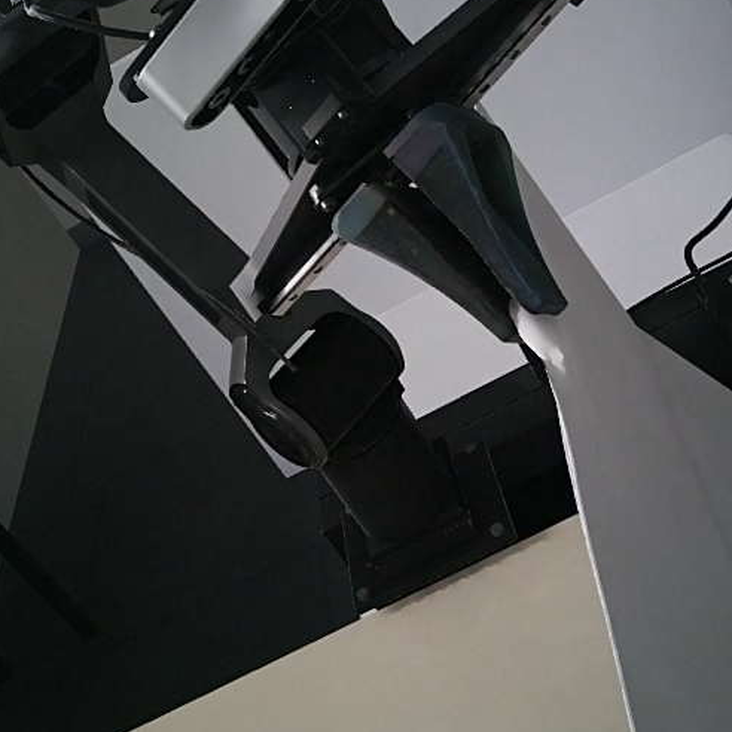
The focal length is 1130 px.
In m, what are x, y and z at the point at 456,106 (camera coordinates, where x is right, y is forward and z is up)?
(0.030, 0.381, 0.088)

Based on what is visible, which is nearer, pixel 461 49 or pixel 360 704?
pixel 461 49

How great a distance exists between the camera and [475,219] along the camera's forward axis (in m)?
0.368

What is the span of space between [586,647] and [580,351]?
0.299 metres

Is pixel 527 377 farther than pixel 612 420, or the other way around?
pixel 527 377

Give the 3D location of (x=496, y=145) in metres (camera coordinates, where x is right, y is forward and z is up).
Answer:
(0.046, 0.396, 0.078)

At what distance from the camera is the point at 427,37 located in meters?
0.372

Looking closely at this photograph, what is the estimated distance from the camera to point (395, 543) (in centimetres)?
77.5

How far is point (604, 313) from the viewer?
1.847 ft

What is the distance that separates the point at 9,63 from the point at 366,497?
34.6cm

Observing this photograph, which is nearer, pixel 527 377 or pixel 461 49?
pixel 461 49

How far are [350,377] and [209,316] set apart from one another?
0.325 feet

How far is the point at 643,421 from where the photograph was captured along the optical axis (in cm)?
48.6

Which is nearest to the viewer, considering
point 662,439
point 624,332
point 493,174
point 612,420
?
point 493,174

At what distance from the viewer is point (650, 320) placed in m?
0.891

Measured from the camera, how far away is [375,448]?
0.731 meters

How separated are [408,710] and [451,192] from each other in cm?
44.0

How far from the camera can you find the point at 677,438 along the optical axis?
55.1 cm

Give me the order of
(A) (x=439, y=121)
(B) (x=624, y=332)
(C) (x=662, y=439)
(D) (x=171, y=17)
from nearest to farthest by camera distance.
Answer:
(D) (x=171, y=17)
(A) (x=439, y=121)
(C) (x=662, y=439)
(B) (x=624, y=332)

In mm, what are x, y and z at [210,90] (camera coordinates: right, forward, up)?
(-47, 340, 83)

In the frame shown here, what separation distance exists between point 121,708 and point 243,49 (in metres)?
1.935

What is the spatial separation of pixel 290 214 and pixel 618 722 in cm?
38.1

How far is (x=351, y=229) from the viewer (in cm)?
38.3
